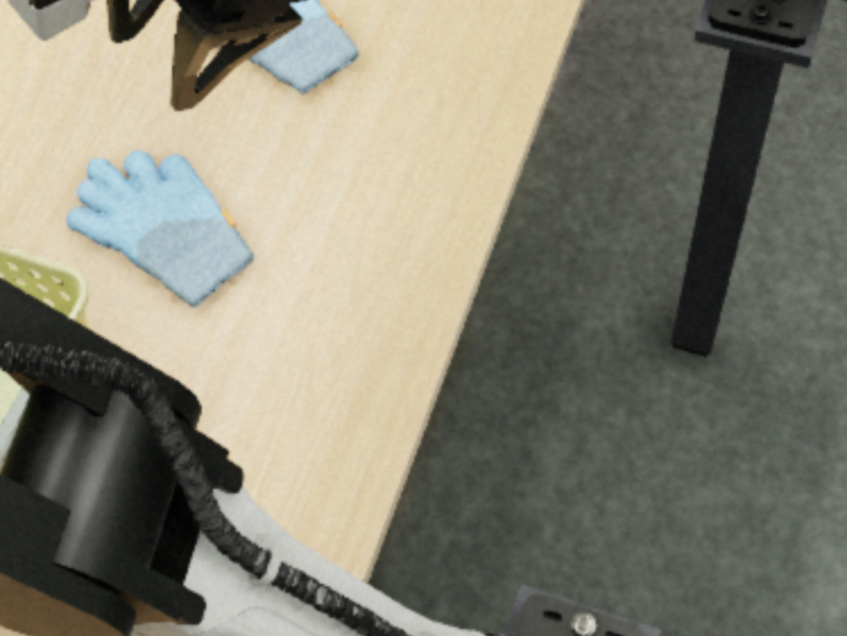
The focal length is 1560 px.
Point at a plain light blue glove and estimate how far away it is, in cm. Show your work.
Location: (170, 229)
Edges: (135, 266), (196, 172)
Span in pixels = sqrt((196 - 135)^2 + (266 - 172)^2) = 112 px
True span ≈ 7.8 cm
Depth = focal length * true span / span in pixels = 1560 * 7.8 / 112 = 108.6 cm
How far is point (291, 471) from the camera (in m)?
0.93
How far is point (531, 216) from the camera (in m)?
1.74
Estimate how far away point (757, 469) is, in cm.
156.7
